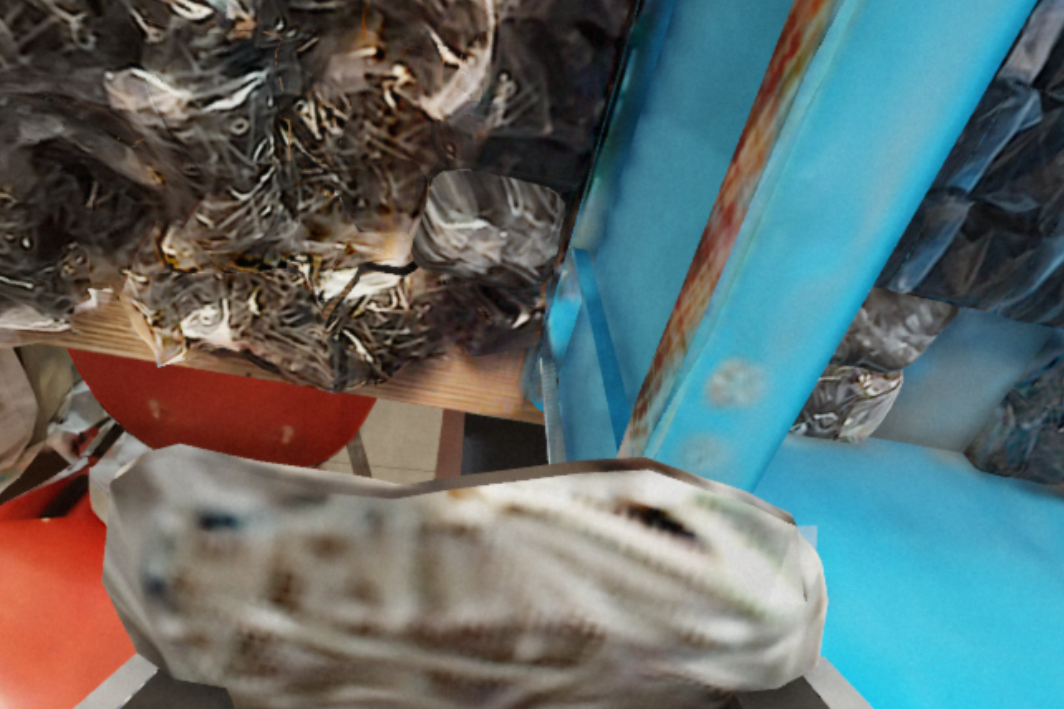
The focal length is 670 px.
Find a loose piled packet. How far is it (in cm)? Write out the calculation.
Pixel: (209, 236)
Endpoints: (154, 206), (296, 225)
Size in pixels = √((296 − 154)² + (225 − 206)²) = 143 px
Real size ≈ 7.1 cm
Distance = focal length × real size ÷ size in pixels = 670 × 7.1 ÷ 143 = 33.3 cm
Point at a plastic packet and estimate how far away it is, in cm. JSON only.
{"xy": [637, 572], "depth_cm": 6.7}
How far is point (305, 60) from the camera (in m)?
0.30
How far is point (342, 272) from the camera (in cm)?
35.2
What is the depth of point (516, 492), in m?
0.07
